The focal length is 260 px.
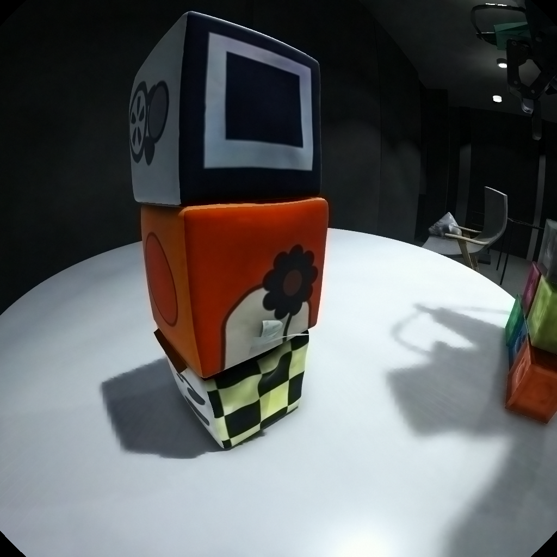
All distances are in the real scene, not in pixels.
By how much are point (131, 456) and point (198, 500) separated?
59 millimetres

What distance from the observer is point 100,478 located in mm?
107

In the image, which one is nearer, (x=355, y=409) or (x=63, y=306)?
(x=355, y=409)

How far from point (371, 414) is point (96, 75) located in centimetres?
107.8

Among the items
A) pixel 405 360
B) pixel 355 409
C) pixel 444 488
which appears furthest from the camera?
pixel 405 360

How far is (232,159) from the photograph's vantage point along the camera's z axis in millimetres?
86

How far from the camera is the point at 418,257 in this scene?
21.76 inches

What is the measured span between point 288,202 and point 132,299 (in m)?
0.34

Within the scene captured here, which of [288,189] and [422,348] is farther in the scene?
[422,348]

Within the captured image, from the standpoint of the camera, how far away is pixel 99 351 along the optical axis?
0.772ft

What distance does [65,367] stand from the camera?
201 mm

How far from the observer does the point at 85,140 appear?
584 mm

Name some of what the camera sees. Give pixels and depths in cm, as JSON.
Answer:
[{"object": "blue patterned cube", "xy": [238, 144], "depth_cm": 8.5}, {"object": "armchair", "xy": [466, 251], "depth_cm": 166.6}]

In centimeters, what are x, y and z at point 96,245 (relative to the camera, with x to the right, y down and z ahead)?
(-61.7, -11.3, 72.0)

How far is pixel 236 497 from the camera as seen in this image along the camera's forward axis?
0.12 meters

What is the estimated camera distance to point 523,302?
0.684ft

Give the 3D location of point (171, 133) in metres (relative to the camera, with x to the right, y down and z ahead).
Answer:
(-0.036, -0.049, 0.074)

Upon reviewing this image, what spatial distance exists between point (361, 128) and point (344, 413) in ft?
6.62
